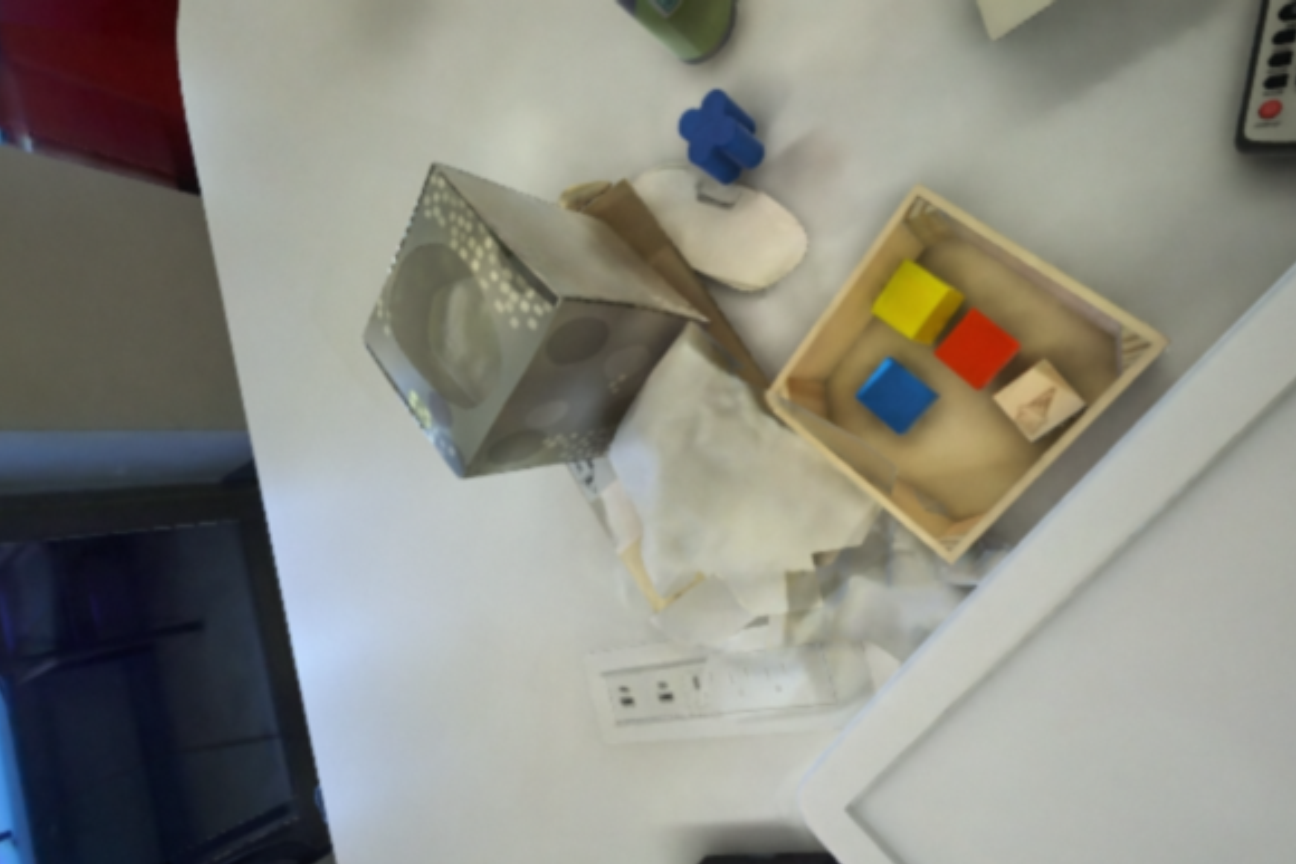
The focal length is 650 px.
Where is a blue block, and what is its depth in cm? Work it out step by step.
Position in the image: (711, 152)
Endpoints: (690, 109), (750, 169)
Apparent size = sqrt((750 - 690)^2 + (169 - 109)^2) = 85 px
Actual size: about 5.2 cm
Distance from the camera = focal length * actual size / apparent size = 650 * 5.2 / 85 = 39.8 cm
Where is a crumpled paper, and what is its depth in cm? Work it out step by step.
Position in the image: (736, 467)
Endpoints: (621, 420), (811, 553)
Apparent size = sqrt((811 - 621)^2 + (553 - 420)^2) = 232 px
Actual size: about 13.4 cm
Distance from the camera = focal length * actual size / apparent size = 650 * 13.4 / 232 = 37.5 cm
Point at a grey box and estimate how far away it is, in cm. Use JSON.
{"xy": [535, 358], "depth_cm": 29.8}
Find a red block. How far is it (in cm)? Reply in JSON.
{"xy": [975, 358], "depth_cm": 32.9}
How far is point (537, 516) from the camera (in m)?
0.548
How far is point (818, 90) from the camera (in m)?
0.393
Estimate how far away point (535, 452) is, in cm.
35.9
